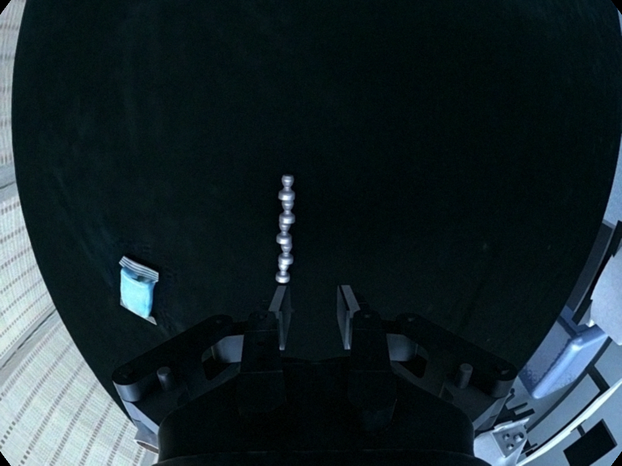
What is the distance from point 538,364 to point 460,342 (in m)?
0.59

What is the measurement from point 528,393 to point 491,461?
0.18 meters

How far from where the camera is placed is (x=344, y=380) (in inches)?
2.72

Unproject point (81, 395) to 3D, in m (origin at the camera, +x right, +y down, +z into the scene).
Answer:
(-0.646, 0.458, 0.431)

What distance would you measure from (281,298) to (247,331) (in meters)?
0.04

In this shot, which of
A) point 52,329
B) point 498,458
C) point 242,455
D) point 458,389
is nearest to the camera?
point 242,455

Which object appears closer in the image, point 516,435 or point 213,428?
point 213,428

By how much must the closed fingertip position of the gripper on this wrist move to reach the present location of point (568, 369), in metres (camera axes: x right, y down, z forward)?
(0.547, 0.248, 0.157)

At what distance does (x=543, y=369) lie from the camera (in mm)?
351

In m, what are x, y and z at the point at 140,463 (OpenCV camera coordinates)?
(-0.478, 0.648, 0.414)

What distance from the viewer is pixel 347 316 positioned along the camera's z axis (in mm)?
117

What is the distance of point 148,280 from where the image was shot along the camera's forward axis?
0.20m

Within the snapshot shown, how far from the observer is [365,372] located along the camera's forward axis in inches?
2.41

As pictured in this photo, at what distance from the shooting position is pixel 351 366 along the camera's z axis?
68mm

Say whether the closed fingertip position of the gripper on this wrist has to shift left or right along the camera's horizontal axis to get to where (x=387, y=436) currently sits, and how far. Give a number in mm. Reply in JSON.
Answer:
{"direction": "right", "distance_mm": 16}

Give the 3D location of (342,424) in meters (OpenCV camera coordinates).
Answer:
(0.008, 0.046, 0.051)

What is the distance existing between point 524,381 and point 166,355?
0.71 metres

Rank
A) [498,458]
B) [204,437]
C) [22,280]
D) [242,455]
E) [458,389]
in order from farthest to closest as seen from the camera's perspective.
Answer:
[22,280] → [498,458] → [458,389] → [204,437] → [242,455]

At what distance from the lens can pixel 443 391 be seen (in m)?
0.07

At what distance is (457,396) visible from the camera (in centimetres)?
6.2

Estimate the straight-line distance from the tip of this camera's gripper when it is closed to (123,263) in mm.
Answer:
174

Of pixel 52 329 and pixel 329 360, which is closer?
pixel 329 360

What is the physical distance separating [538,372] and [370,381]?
636 millimetres

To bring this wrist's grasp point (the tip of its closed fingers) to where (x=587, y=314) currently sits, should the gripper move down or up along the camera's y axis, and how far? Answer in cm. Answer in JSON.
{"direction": "down", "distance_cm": 8.4}

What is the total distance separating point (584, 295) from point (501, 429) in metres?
0.40

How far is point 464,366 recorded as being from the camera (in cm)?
6.7

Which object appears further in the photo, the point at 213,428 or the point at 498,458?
the point at 498,458
